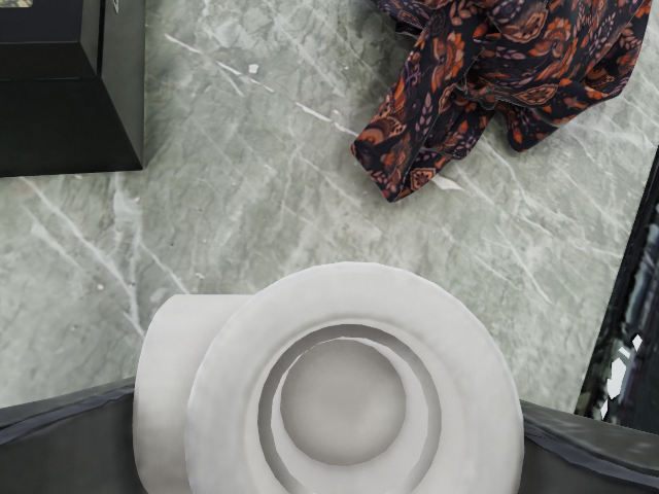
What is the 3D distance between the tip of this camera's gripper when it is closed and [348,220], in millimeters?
189

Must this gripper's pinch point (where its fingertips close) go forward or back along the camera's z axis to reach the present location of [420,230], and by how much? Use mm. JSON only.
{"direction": "forward", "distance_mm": 188}

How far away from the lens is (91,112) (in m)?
0.232

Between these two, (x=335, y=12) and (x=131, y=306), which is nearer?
(x=131, y=306)

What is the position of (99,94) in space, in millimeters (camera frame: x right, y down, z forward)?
(-103, -68, 221)

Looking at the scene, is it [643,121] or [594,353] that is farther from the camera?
[643,121]

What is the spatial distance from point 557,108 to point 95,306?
0.268 meters

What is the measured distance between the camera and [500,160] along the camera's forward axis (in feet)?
1.025

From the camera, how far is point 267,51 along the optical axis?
326mm

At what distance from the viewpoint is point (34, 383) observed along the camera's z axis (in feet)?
0.769

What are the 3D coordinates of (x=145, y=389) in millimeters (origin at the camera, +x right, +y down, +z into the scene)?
(-26, 20, 70)

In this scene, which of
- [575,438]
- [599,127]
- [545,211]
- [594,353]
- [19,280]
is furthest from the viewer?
[599,127]

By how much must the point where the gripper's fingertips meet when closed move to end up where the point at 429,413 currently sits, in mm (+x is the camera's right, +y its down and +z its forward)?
(17, -4, -43)

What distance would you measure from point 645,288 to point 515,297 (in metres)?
0.079

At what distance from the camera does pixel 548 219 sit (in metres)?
0.300

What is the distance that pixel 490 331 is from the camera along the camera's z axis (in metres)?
0.269

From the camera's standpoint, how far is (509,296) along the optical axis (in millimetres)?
278

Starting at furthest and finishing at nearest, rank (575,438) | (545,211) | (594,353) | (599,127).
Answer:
(599,127)
(545,211)
(594,353)
(575,438)

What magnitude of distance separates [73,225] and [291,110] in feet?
0.468

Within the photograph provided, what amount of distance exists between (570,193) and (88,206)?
0.285 m

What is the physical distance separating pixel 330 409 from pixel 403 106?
0.190m

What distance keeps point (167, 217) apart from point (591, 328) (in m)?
0.243

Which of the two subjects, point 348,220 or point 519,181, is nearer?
point 348,220

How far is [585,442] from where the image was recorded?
0.149 ft

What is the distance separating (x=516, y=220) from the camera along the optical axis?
0.297 metres

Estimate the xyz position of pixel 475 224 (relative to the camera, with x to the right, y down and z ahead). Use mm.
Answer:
(86, -13, 293)

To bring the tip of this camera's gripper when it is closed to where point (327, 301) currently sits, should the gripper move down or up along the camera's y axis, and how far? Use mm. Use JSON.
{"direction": "up", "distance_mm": 18}
